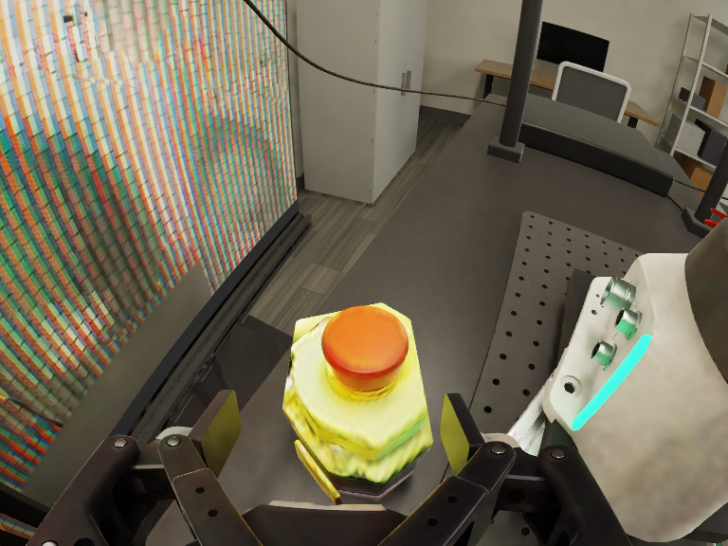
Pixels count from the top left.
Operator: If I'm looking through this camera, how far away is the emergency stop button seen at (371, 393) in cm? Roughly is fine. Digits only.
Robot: 16
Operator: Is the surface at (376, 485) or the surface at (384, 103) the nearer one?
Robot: surface at (376, 485)
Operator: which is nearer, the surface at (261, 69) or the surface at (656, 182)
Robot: surface at (656, 182)
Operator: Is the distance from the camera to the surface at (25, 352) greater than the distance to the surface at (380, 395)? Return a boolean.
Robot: true
